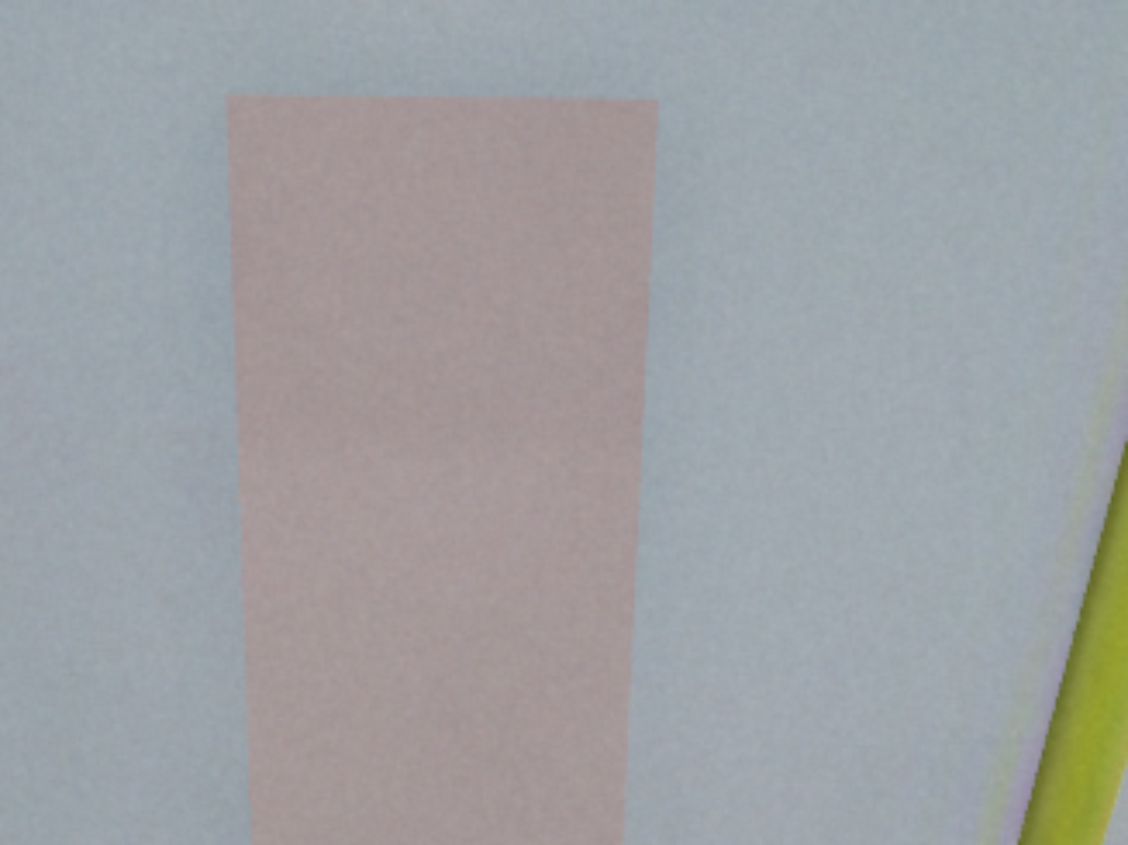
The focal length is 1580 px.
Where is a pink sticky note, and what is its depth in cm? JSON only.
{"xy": [412, 281], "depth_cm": 7.4}
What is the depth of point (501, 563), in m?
0.079
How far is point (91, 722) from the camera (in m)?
0.128
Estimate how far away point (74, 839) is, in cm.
13.4
